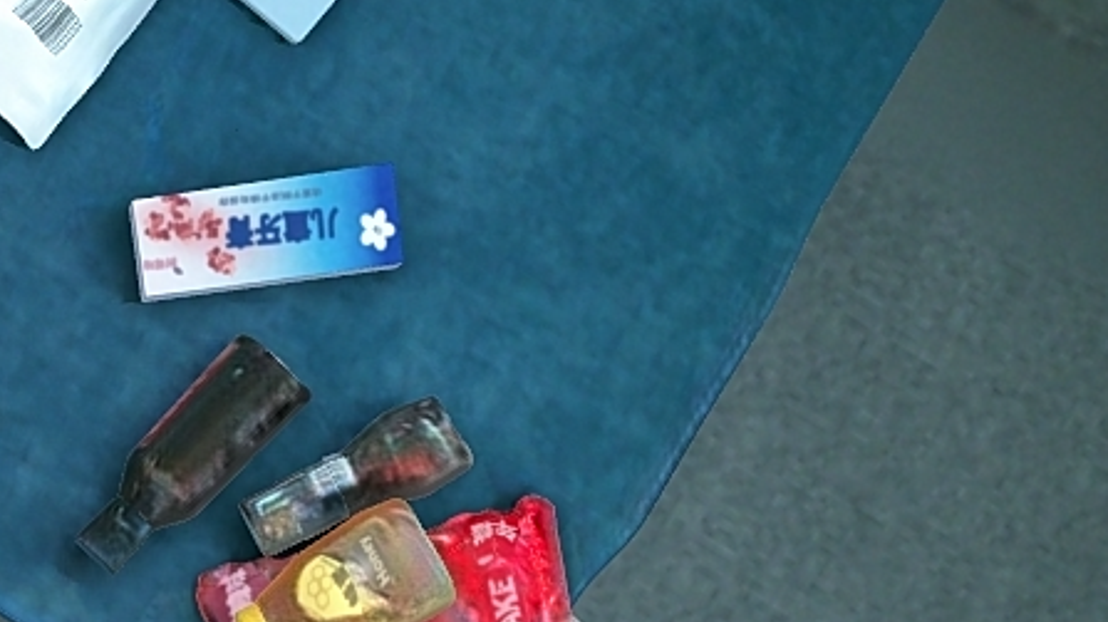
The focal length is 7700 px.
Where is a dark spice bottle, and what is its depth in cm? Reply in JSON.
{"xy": [397, 447], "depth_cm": 444.0}
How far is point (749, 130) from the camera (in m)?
4.517
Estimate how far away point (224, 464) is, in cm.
443.7
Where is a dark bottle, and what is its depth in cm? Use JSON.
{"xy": [202, 439], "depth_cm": 443.0}
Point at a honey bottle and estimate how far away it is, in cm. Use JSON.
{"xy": [353, 605], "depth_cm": 441.3}
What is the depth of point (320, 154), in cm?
449.9
